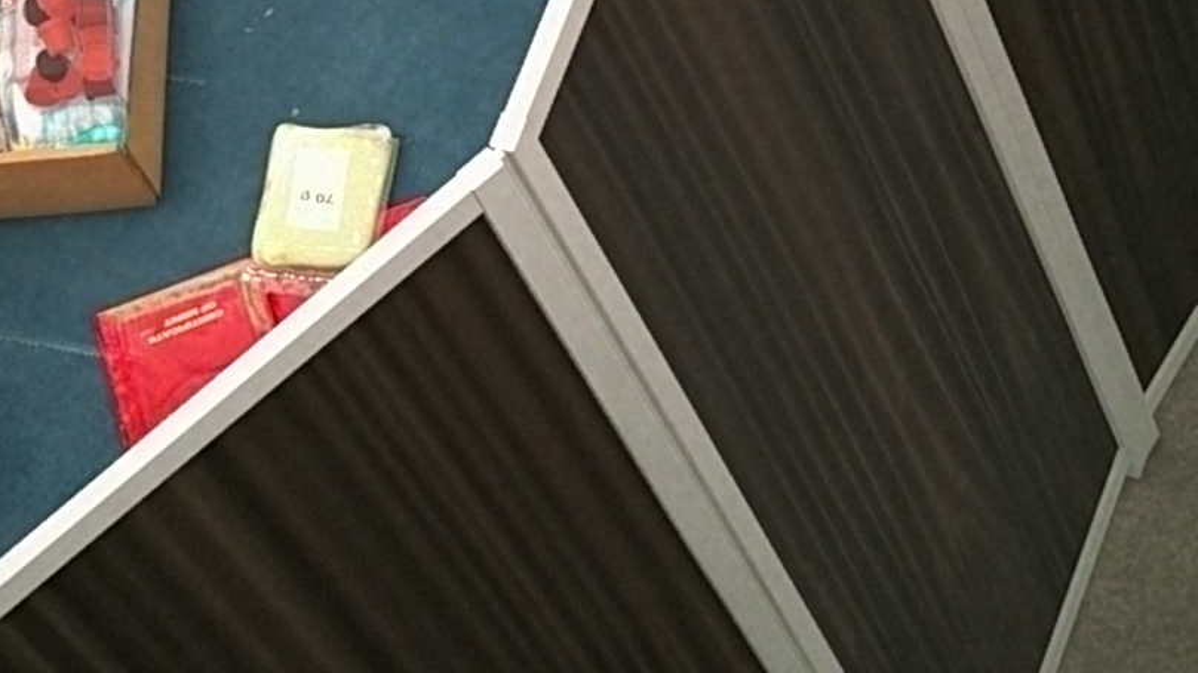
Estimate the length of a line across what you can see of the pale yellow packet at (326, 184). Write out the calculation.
Actual size ~ 14.6 cm
Edge pixels: (305, 286), (339, 129)
Size in pixels = sqrt((339 - 305)**2 + (286 - 129)**2) = 161 px
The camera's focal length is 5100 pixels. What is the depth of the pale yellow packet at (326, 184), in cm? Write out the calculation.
Distance = focal length * actual size / size in pixels = 5100 * 14.6 / 161 = 462.5 cm
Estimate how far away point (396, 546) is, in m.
3.572
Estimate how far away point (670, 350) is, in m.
3.678
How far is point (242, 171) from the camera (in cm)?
452.9
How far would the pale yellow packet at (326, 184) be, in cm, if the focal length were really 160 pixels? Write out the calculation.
Distance = focal length * actual size / size in pixels = 160 * 14.6 / 161 = 14.5 cm
